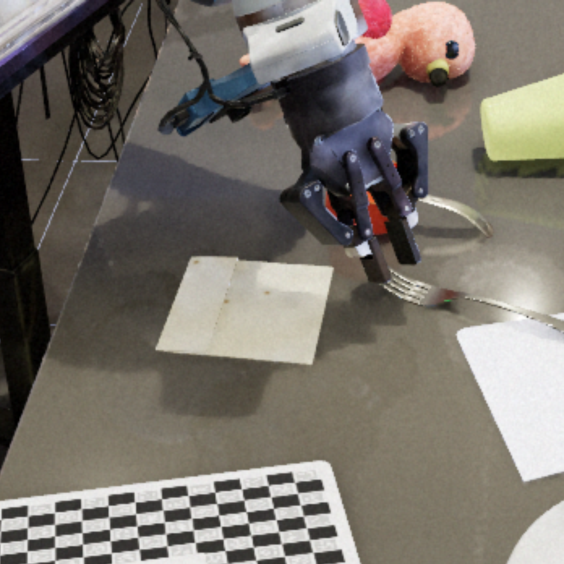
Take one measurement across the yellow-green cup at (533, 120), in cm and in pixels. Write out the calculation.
True size ≈ 6.6 cm
Opposite edges: (531, 84), (536, 158)
Size in the image = √((536 - 531)² + (158 - 84)²) = 74 px
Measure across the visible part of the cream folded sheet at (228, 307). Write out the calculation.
True size ≈ 12.3 cm
Opposite edges: (173, 302), (322, 316)
Size in the image = √((322 - 173)² + (316 - 302)²) = 150 px
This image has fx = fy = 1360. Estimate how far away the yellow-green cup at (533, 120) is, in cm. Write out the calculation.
Distance = focal length × true size / size in the image = 1360 × 6.6 / 74 = 121.3 cm
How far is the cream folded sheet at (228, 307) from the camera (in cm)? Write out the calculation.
Distance = focal length × true size / size in the image = 1360 × 12.3 / 150 = 111.5 cm
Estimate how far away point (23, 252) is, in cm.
200.0
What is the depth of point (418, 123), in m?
1.039
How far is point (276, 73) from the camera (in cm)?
92.7
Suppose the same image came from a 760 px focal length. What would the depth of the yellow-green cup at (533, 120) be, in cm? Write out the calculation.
Distance = focal length × true size / size in the image = 760 × 6.6 / 74 = 67.8 cm
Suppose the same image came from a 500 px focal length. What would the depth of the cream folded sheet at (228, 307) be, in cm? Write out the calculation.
Distance = focal length × true size / size in the image = 500 × 12.3 / 150 = 41.0 cm
